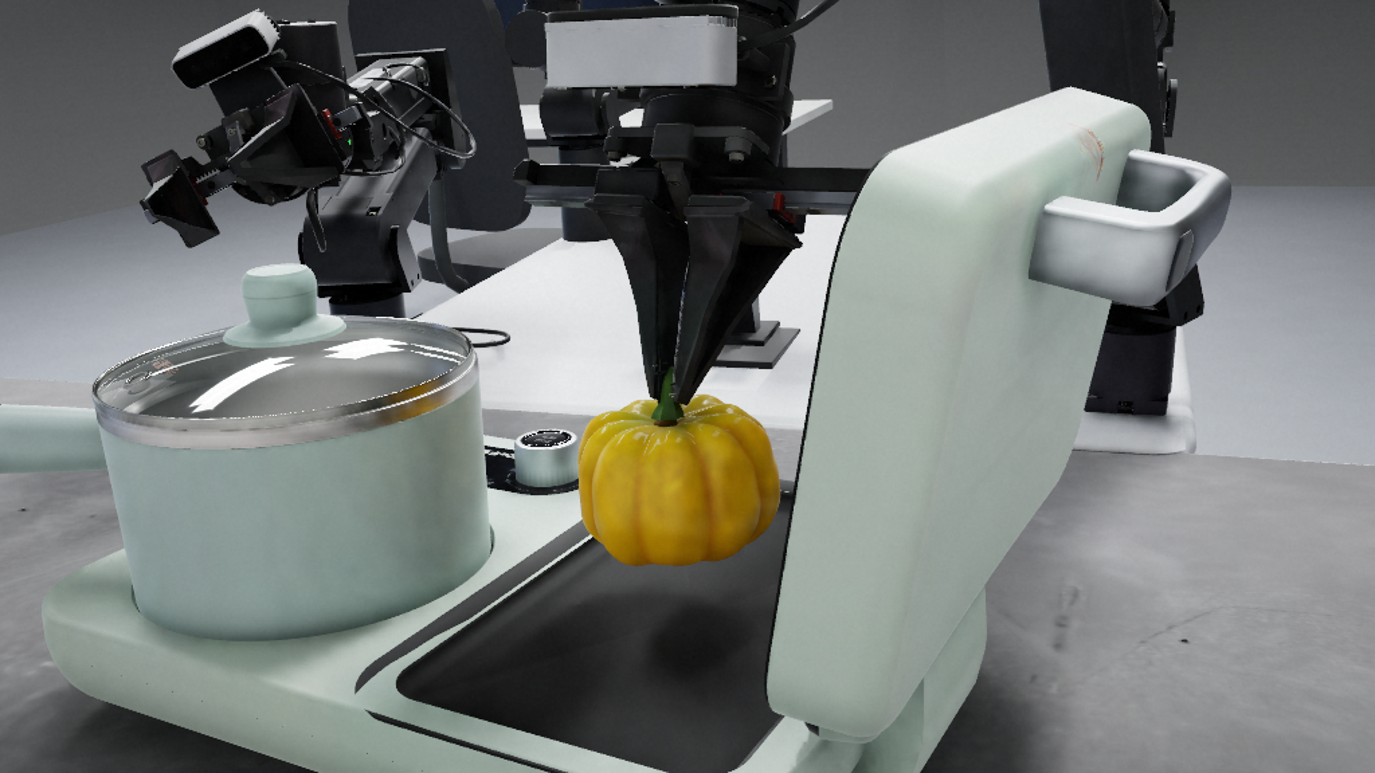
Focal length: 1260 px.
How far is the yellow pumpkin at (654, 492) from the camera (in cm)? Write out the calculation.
Real size ≈ 8.1 cm
Edges: (591, 535), (759, 421)
Size in pixels = √((759 - 591)² + (535 - 421)²) = 203 px
Depth = focal length · real size / size in pixels = 1260 · 8.1 / 203 = 50.3 cm
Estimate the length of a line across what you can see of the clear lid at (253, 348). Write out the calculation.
Real size ≈ 14.5 cm
Edges: (111, 366), (444, 324)
Size in pixels = √((444 - 111)² + (366 - 324)²) = 336 px
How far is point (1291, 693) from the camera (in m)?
0.533
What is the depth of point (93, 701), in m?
0.566
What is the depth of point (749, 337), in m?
1.056
